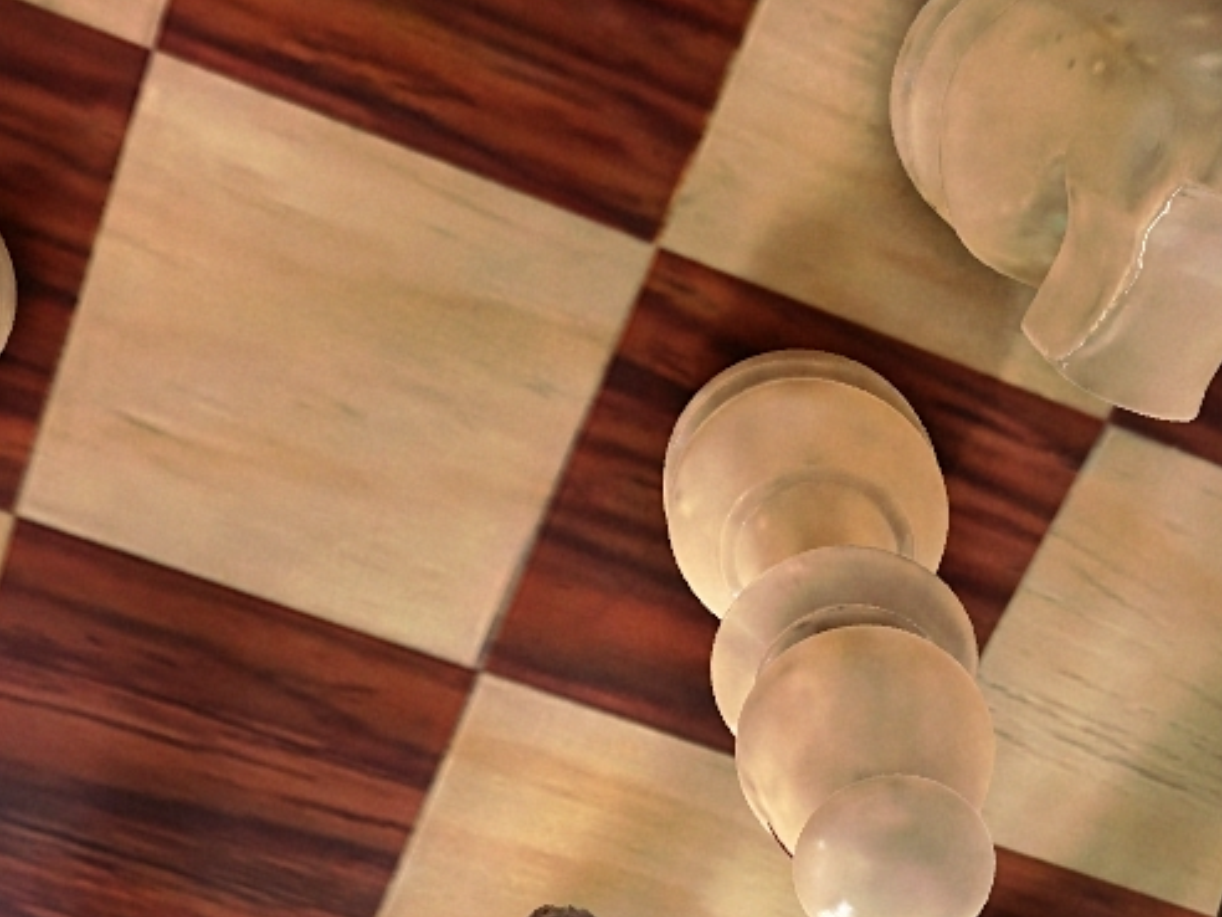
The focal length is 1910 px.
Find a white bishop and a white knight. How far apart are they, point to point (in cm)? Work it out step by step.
White bishop: pixel (855, 731), depth ~ 8.2 cm
White knight: pixel (1128, 217), depth ~ 8.0 cm
Difference across the image ~ 2.4 cm
Depth difference = 8.2 - 8.0 = 0.2 cm
Distance = sqrt(difference across the image**2 + depth difference**2) = sqrt(2.4**2 + 0.2**2) = 2.4 cm
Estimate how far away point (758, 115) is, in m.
0.11
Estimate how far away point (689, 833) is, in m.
0.13
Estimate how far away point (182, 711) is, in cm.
12.4
